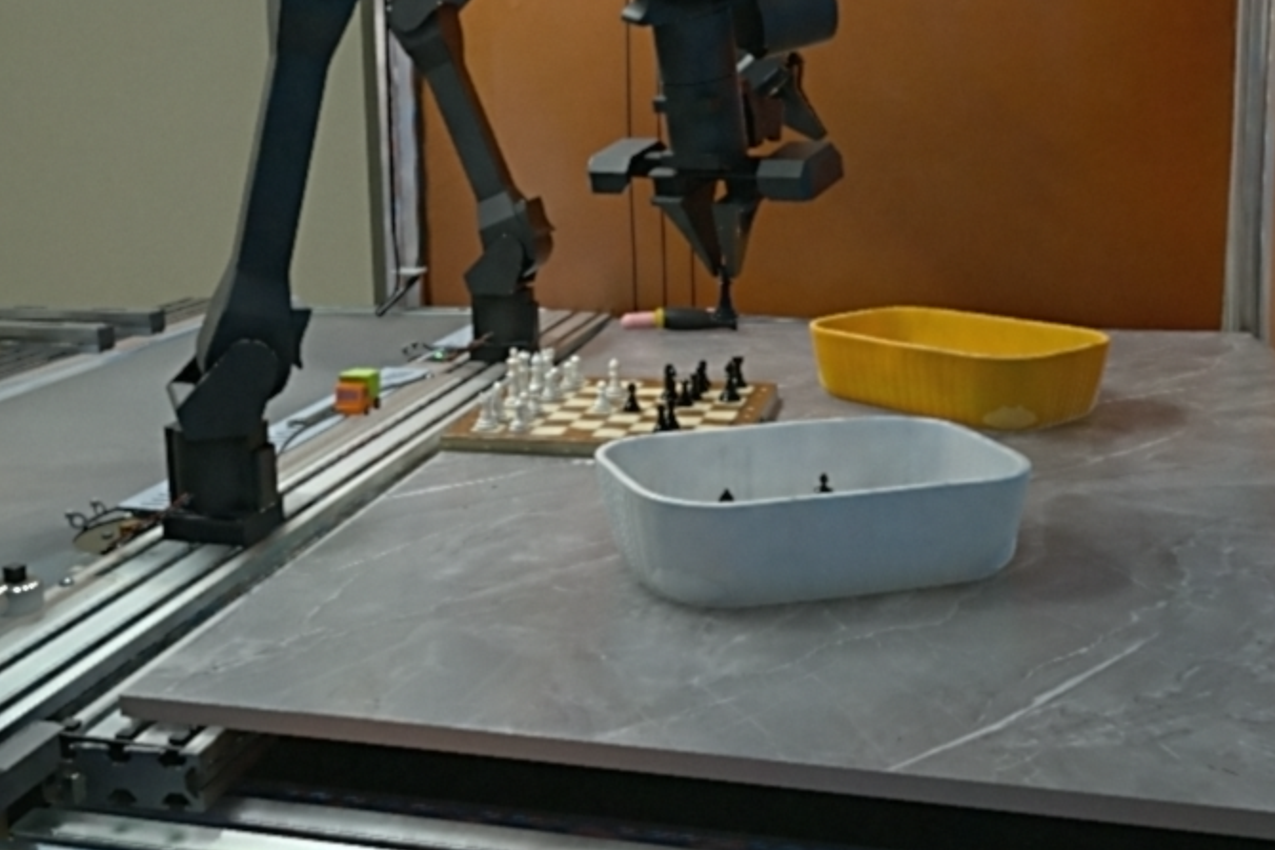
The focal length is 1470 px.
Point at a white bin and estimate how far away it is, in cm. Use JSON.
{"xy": [910, 505], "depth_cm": 82.4}
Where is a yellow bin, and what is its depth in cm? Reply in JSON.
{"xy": [913, 347], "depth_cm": 122.8}
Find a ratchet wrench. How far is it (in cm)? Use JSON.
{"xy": [16, 601], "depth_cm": 83.2}
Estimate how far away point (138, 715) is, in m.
0.730
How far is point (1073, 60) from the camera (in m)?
1.619
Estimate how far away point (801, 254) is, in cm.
176.6
